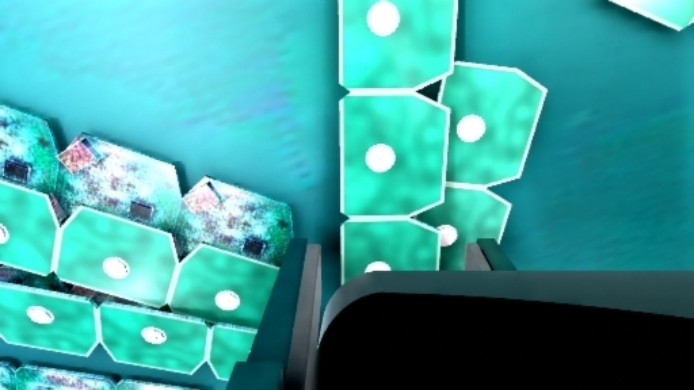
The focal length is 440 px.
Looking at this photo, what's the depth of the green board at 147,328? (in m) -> 0.116m
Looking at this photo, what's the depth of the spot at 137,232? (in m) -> 0.108m
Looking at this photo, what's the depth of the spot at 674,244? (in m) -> 0.121m
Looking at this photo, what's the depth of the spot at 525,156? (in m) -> 0.105m
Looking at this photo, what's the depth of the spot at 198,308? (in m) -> 0.118m
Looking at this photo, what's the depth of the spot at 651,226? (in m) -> 0.118m
